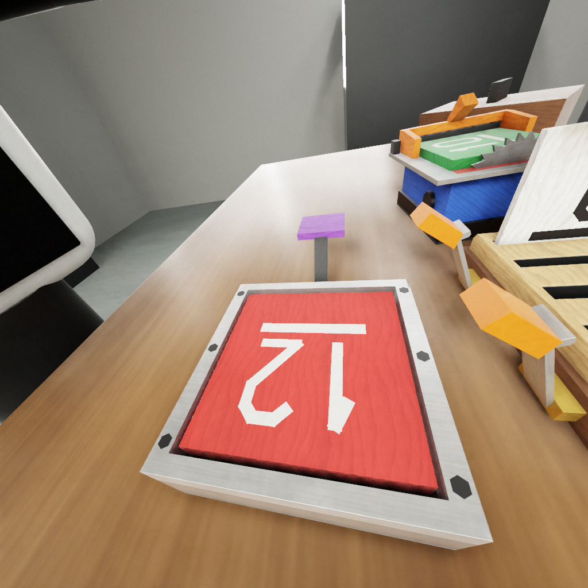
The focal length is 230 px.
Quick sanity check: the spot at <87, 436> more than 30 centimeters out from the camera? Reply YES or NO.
NO
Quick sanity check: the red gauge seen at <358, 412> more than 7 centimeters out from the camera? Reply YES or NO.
YES
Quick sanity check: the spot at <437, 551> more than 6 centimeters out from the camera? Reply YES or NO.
YES
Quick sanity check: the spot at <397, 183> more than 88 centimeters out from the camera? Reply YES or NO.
NO
